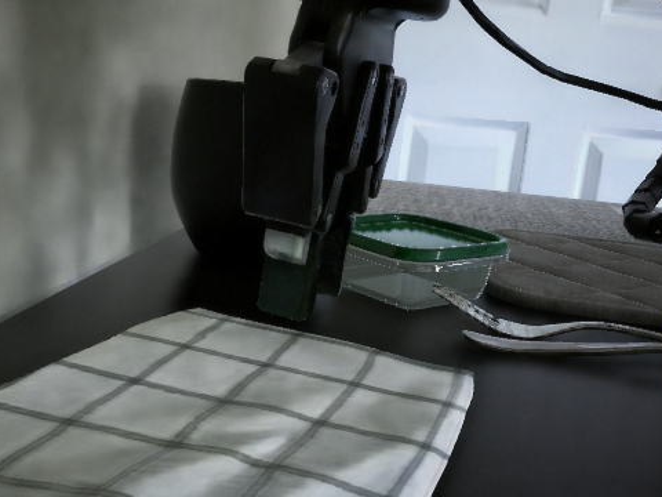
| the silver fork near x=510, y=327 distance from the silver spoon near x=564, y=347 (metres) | 0.038 |
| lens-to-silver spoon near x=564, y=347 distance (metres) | 0.367 |
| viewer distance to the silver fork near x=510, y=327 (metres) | 0.401 |
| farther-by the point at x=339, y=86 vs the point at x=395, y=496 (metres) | 0.068 |
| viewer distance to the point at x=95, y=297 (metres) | 0.396 |
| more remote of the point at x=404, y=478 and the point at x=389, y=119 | point at x=389, y=119 |
